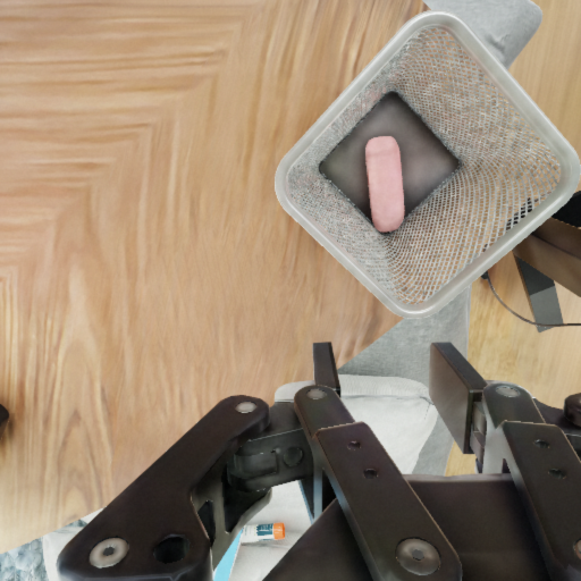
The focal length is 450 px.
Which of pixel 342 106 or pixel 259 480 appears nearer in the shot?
pixel 259 480

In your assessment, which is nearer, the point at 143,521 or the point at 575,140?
the point at 143,521

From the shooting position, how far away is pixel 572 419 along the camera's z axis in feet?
0.37

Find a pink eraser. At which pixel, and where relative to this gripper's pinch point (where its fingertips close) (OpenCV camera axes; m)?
[380,149], offset (0.023, -0.116, 0.112)

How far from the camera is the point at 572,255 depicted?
2.792ft

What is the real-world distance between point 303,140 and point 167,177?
148 millimetres

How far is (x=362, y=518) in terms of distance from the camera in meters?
0.07

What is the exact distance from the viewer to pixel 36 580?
1.03 m

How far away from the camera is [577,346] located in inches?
56.98

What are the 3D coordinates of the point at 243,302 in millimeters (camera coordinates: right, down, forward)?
(-35, 9, 329)

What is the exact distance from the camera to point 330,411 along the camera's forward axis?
109 millimetres

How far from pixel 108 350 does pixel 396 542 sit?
32.5 cm

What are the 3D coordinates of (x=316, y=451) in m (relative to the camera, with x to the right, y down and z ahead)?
(0.005, 0.034, 0.096)

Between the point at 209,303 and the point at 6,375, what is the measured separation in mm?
183

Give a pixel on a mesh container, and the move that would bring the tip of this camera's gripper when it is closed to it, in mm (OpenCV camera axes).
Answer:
(417, 142), offset (48, -122, 119)

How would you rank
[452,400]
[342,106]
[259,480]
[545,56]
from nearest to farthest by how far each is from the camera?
[259,480]
[452,400]
[342,106]
[545,56]

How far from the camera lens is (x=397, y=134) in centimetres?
28.4

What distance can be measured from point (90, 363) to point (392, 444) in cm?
54.7

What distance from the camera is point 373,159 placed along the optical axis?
0.912 ft

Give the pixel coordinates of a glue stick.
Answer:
(274, 530)
